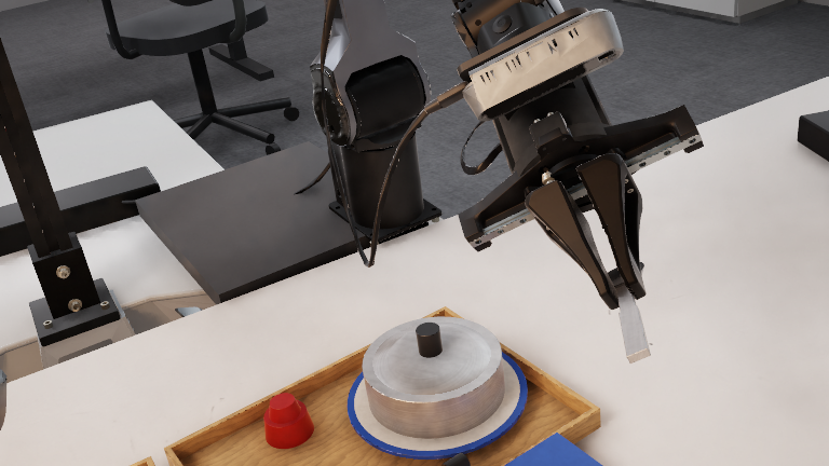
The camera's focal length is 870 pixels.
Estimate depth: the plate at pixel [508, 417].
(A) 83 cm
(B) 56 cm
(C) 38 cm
B
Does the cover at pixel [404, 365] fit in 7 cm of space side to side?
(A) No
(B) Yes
A
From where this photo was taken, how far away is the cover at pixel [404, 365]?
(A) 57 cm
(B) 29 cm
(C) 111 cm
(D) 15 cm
A
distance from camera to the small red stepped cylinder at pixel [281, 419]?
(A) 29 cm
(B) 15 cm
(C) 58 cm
C
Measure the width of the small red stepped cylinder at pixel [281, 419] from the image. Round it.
3 cm
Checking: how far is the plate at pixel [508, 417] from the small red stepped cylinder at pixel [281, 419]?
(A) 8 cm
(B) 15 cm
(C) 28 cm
B
